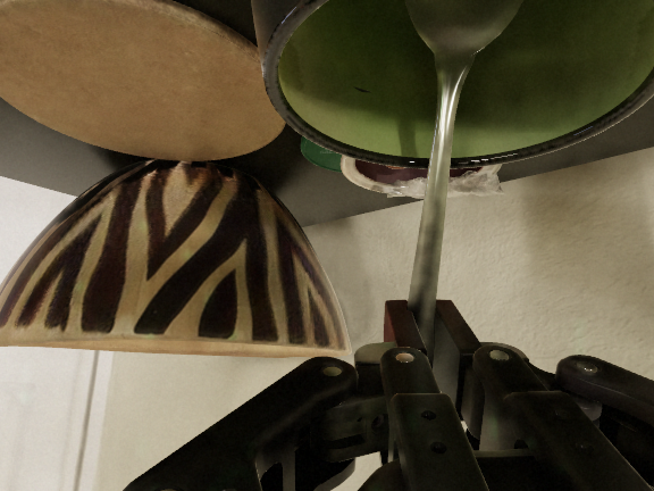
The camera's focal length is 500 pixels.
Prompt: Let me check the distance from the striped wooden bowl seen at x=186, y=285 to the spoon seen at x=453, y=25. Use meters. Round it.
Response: 0.24

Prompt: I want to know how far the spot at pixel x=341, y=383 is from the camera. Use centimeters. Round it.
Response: 11

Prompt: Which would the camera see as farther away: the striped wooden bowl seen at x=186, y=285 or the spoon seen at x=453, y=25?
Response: striped wooden bowl

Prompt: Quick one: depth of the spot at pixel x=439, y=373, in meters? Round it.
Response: 0.15

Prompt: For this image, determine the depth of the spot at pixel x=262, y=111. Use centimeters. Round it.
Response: 33

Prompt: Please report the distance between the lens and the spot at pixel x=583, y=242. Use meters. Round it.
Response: 0.39

